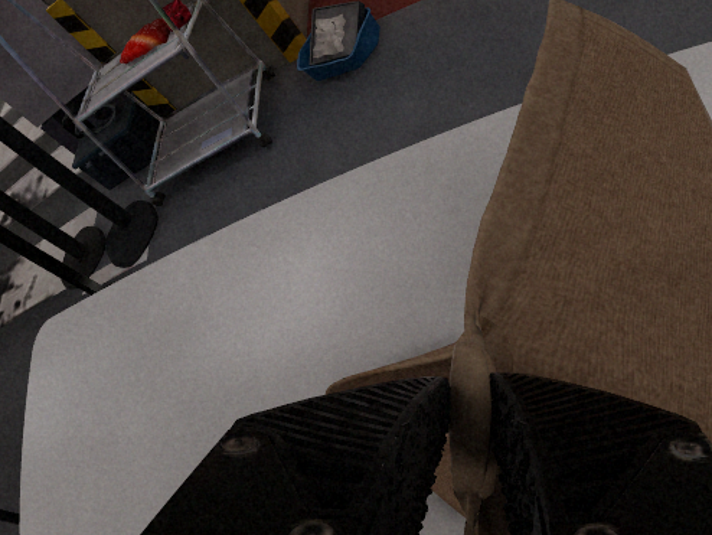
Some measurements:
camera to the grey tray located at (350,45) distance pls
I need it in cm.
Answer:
195 centimeters
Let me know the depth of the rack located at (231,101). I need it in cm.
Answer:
184 centimeters
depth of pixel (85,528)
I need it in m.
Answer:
0.53 meters
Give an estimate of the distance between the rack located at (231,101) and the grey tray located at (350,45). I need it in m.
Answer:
0.47 meters
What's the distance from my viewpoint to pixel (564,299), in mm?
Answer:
148 millimeters
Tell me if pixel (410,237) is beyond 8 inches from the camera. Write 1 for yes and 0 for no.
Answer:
1
